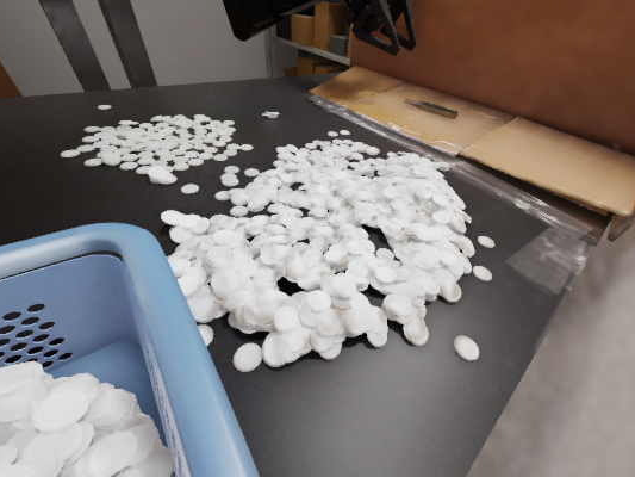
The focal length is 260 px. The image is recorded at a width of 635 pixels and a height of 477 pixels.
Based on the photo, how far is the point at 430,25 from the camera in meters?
0.46

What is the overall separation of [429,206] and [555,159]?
227 millimetres

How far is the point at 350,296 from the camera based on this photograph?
0.17 metres

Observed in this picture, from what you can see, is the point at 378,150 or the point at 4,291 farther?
the point at 378,150

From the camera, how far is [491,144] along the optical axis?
33.7 cm

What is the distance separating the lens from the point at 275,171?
289 mm

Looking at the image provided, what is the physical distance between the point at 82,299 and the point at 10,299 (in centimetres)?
2.1

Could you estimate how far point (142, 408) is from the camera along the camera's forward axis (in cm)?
13.1

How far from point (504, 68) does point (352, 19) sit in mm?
263

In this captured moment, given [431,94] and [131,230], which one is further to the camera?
[431,94]

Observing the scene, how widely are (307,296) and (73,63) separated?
743 millimetres

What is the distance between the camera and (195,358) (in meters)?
0.09

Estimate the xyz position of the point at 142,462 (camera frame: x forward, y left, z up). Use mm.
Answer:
(107, 66, -86)

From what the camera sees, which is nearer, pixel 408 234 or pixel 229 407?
pixel 229 407

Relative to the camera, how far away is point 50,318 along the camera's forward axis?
12.9cm

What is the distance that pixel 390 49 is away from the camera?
1.392ft

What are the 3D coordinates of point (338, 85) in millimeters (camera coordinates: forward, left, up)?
(550, -52, 328)
